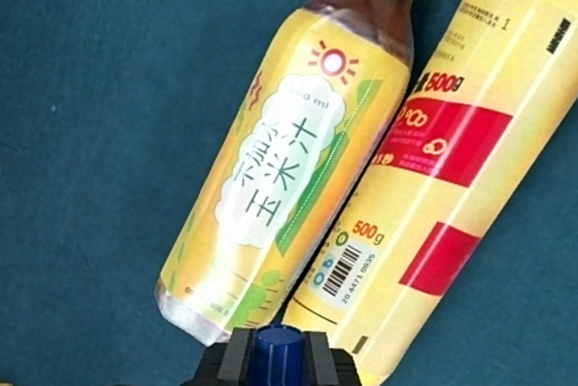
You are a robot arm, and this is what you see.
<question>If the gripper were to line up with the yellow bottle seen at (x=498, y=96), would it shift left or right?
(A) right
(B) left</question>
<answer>A</answer>
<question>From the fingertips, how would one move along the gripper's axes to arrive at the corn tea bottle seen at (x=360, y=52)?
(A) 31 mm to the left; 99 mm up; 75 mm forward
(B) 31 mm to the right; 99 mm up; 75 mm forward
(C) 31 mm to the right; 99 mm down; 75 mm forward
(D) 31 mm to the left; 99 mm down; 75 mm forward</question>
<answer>B</answer>
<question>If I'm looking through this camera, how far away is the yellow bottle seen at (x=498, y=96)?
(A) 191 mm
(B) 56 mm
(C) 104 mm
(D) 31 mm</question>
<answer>A</answer>
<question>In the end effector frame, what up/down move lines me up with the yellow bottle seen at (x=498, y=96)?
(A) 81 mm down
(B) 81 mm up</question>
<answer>B</answer>
